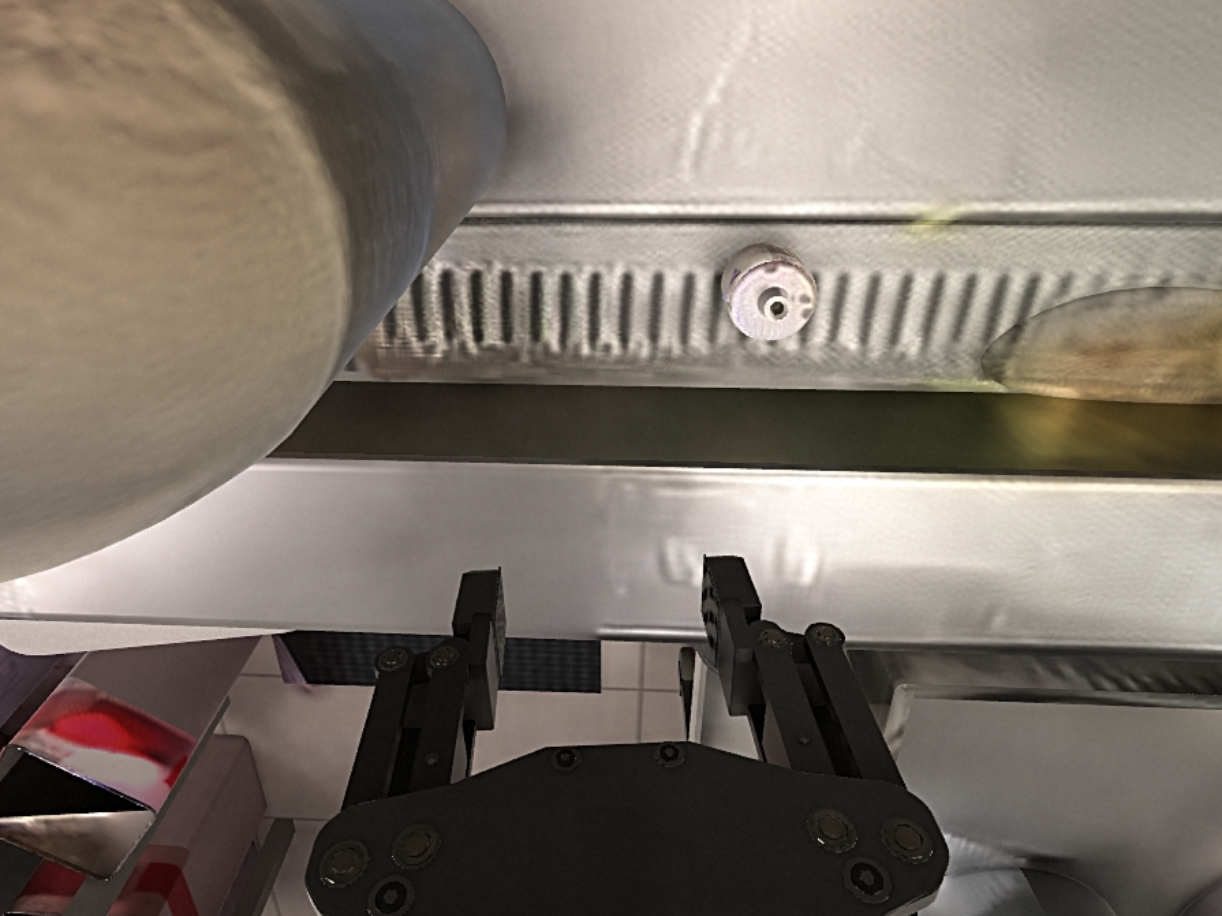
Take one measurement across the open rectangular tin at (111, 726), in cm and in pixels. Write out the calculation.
Physical size ~ 21.0 cm
Opposite edges: (52, 692), (184, 769)
Size in the image = sqrt((184 - 52)**2 + (769 - 692)**2) = 153 px
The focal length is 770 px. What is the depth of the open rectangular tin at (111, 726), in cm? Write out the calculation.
Distance from the camera = focal length * physical size / size in the image = 770 * 21.0 / 153 = 105.7 cm
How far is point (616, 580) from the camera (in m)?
0.288
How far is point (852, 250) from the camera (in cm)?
29.4
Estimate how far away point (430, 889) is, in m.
0.104
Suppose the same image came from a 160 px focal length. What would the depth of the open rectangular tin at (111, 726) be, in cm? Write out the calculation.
Distance from the camera = focal length * physical size / size in the image = 160 * 21.0 / 153 = 22.0 cm
